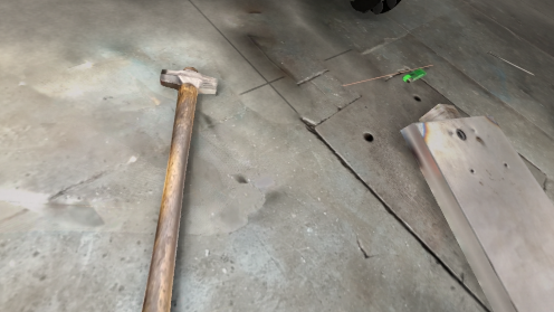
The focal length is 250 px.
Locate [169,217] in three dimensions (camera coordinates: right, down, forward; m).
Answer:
(-0.126, 0.067, 0.268)

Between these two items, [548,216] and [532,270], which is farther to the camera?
[548,216]

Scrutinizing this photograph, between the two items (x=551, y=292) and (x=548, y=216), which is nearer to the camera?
(x=551, y=292)

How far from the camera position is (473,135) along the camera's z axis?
468 millimetres

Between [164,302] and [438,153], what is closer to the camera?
[164,302]

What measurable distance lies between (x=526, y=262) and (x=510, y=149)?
0.194m

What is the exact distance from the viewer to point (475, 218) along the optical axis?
390 millimetres

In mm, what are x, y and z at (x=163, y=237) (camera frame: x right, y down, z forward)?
(-127, 86, 257)

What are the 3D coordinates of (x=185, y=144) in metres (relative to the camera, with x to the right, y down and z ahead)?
(-0.129, -0.016, 0.320)

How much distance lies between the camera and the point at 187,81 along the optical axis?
368 millimetres

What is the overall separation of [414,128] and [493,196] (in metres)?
0.144

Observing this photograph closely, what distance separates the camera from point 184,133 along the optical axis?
32.5 cm

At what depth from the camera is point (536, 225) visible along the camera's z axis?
1.426 feet

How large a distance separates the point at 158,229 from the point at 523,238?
0.488 m

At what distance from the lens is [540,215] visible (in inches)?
17.63

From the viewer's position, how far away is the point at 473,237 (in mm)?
378

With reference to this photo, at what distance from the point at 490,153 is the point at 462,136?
54 mm

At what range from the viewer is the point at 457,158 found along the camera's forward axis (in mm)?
428

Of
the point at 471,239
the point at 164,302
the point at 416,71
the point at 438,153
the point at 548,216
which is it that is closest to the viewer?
the point at 164,302

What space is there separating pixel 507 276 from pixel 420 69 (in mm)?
483

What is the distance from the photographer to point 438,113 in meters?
0.538

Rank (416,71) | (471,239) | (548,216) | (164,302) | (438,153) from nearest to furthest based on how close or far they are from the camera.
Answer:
(164,302), (471,239), (438,153), (548,216), (416,71)

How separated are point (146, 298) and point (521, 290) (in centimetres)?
44.2
